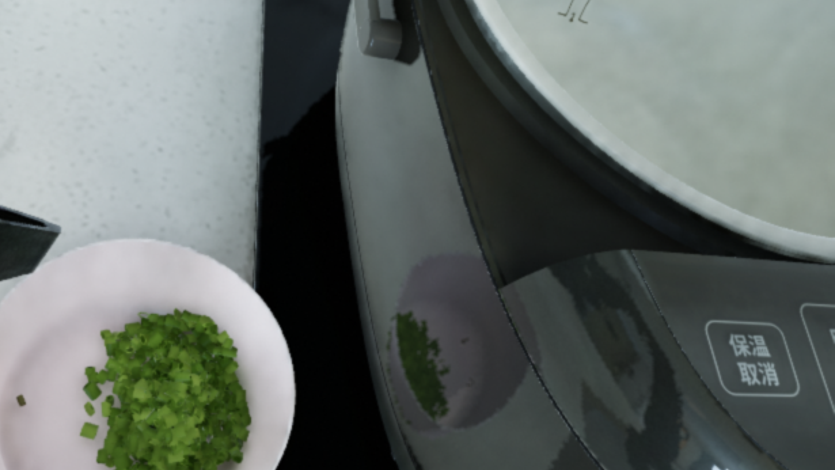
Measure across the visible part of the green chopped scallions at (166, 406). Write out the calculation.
True size ≈ 2.1 cm
Edge pixels: (145, 420), (191, 392)
Apparent size = √((191 − 145)² + (420 − 392)²) = 54 px
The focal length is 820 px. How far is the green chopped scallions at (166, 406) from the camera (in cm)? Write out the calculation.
Distance = focal length × true size / apparent size = 820 × 2.1 / 54 = 31.9 cm
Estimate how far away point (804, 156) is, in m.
0.403
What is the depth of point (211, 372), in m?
0.353
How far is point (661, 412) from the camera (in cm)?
19.1
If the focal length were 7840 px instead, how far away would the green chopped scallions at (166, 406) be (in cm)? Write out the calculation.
Distance = focal length × true size / apparent size = 7840 × 2.1 / 54 = 304.9 cm
